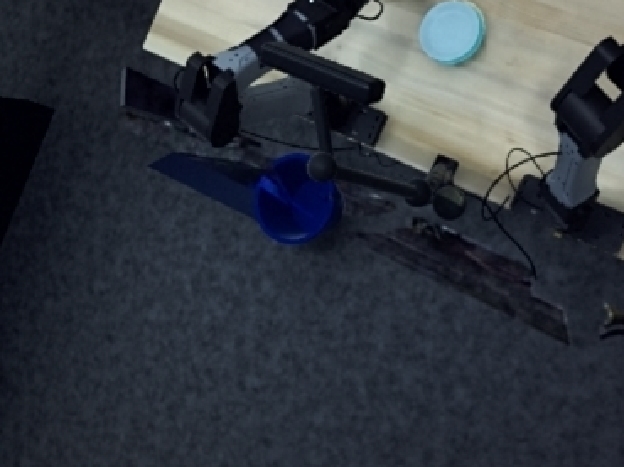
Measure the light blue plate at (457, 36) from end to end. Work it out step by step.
Real size ~ 11.3 cm
Edge pixels: (426, 53), (471, 8)
Size in pixels = sqrt((471 - 426)**2 + (53 - 8)**2) = 64 px
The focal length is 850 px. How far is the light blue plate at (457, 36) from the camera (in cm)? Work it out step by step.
Distance = focal length * real size / size in pixels = 850 * 11.3 / 64 = 150.1 cm
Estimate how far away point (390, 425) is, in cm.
246.8
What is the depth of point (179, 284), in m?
2.839
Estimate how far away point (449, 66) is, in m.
1.574
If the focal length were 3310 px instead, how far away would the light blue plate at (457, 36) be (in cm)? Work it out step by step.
Distance = focal length * real size / size in pixels = 3310 * 11.3 / 64 = 584.4 cm
